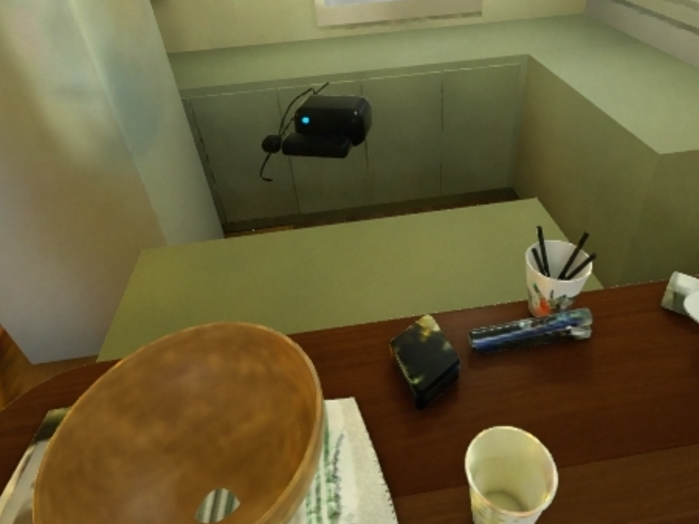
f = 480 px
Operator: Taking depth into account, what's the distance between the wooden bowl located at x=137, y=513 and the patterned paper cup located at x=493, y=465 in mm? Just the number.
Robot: 394
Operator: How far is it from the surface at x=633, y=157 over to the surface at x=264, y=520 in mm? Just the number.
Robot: 1624
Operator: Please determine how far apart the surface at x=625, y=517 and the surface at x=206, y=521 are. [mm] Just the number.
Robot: 462
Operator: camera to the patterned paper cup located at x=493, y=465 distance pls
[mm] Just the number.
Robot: 542
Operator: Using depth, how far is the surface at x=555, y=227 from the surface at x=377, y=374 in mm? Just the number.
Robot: 696
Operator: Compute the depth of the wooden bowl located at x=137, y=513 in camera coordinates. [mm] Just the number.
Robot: 567
